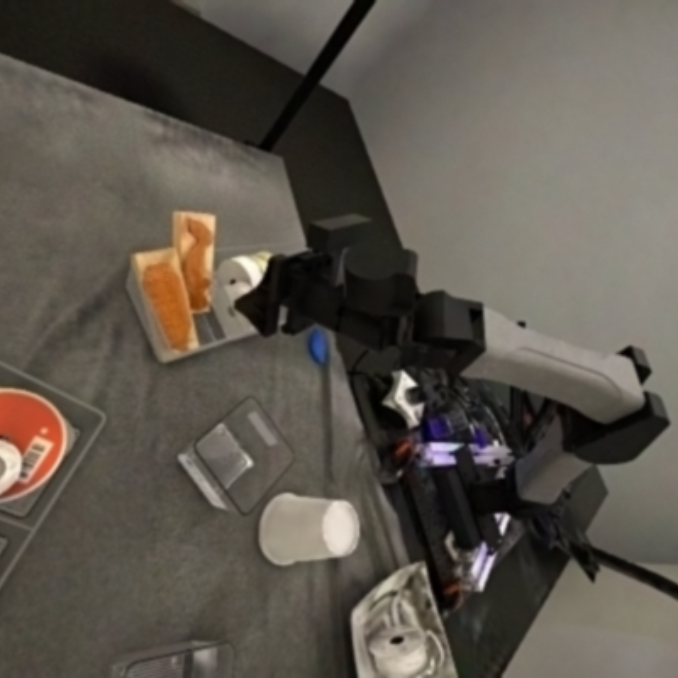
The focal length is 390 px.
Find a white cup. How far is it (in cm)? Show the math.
Position in the image: (283, 526)
Opposite edges: (259, 529), (359, 529)
Apparent span = 359 - 259 = 100 px
Real span ~ 13.2 cm
Depth = focal length * real span / apparent span = 390 * 13.2 / 100 = 51.5 cm
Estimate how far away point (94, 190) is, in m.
0.534
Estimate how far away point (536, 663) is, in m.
1.361
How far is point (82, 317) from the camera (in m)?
0.466
